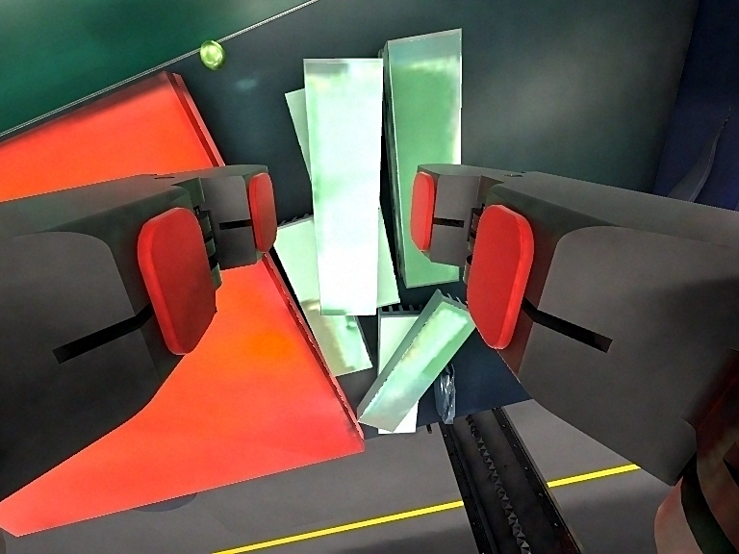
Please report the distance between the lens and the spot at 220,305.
Around 10.0 in.
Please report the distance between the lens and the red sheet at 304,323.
Around 11.4 in.
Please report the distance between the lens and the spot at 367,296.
Around 8.8 in.
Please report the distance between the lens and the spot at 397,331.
Around 11.2 in.
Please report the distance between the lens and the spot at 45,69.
Around 7.6 in.
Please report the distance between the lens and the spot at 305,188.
Around 9.4 in.
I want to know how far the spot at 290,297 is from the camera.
Around 10.8 in.
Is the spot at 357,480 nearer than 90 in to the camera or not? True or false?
True.
